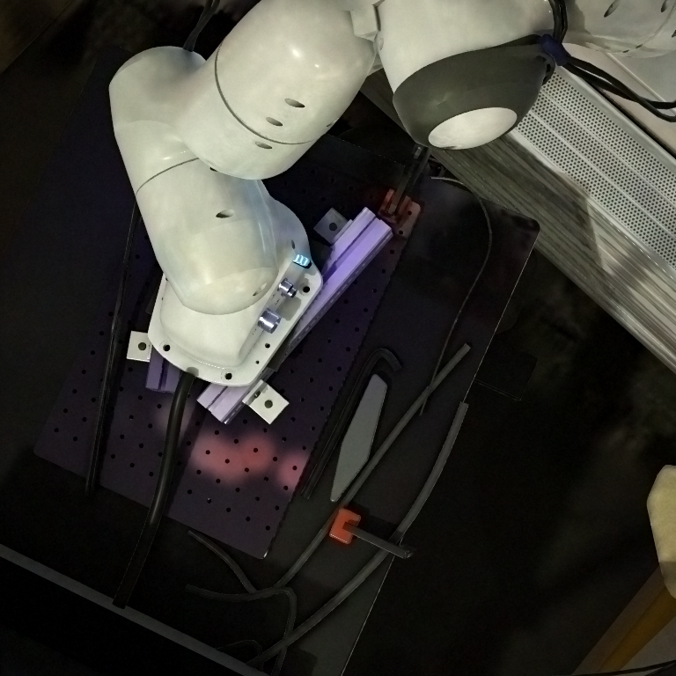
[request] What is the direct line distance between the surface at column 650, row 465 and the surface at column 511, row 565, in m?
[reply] 0.3 m.
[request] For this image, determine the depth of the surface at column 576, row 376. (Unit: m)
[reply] 2.4 m.
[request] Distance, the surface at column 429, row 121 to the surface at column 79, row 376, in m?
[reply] 0.8 m.
